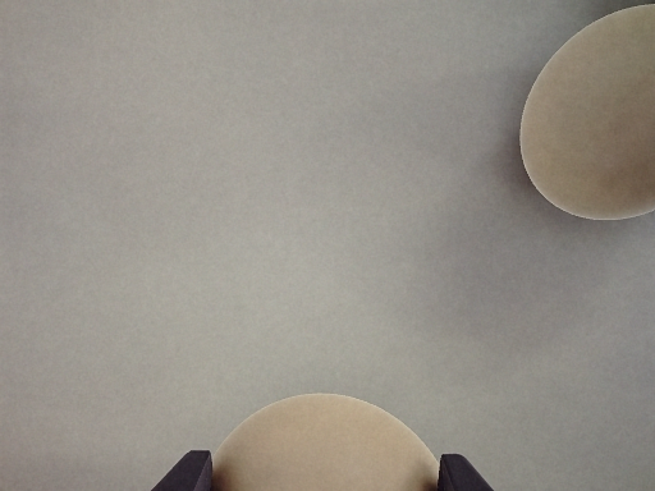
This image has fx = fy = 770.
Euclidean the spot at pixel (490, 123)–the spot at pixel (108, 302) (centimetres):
10
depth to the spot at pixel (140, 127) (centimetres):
19
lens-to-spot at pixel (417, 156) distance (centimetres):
19
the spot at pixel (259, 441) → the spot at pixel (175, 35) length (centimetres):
12
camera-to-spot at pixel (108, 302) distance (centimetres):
18
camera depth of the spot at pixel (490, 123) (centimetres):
19
